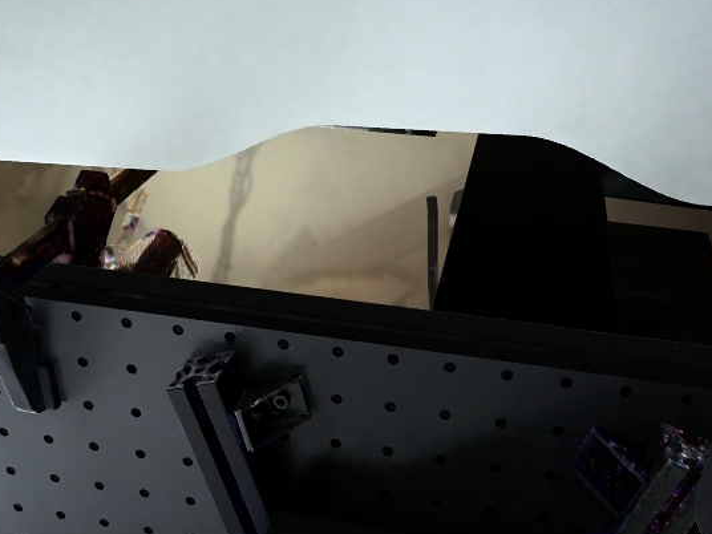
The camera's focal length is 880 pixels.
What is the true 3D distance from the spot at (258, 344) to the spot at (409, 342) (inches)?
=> It comes to 3.2 inches.
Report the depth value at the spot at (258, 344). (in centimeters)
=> About 47.9 centimeters from the camera.
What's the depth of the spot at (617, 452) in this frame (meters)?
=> It's roughly 0.440 meters from the lens.
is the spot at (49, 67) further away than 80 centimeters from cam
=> No.
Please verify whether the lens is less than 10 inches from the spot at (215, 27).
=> No.
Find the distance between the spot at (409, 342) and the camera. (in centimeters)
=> I'd say 46.4 centimeters.
